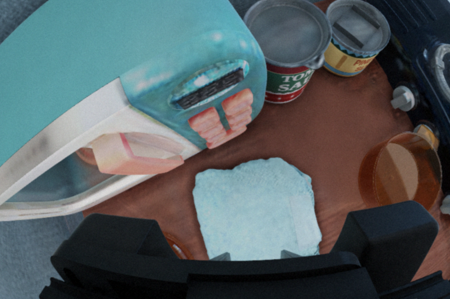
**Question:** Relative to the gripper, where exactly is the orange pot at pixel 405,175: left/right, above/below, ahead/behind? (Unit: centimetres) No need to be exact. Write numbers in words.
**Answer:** right by seventeen centimetres / up by zero centimetres / forward by eight centimetres

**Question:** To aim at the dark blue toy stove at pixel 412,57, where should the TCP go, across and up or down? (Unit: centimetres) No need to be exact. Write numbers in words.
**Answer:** right by seventeen centimetres / up by thirteen centimetres

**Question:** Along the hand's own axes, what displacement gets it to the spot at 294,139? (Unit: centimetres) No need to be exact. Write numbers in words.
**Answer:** right by four centimetres / up by four centimetres / forward by eleven centimetres

